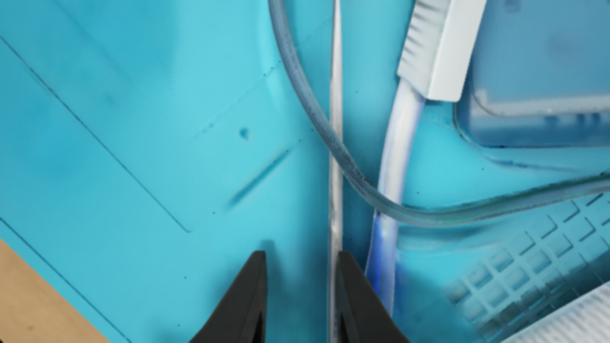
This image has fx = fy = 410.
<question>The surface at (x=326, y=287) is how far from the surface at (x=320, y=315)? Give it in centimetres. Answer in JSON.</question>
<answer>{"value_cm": 0.9}</answer>
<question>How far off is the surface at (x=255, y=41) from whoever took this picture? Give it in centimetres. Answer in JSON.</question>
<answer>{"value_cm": 11.0}</answer>
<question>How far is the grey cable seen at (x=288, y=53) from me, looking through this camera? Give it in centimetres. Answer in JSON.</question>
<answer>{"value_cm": 8.8}</answer>
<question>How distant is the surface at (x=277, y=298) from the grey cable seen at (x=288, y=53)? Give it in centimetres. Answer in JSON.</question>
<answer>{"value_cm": 7.2}</answer>
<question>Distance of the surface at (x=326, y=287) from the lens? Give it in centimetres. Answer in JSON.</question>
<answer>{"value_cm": 12.2}</answer>
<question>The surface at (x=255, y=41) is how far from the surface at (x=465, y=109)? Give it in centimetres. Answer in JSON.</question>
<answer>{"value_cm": 5.9}</answer>
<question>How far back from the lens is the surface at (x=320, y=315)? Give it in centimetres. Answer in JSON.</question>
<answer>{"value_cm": 12.3}</answer>
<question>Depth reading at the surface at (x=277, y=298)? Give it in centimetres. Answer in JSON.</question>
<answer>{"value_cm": 12.2}</answer>
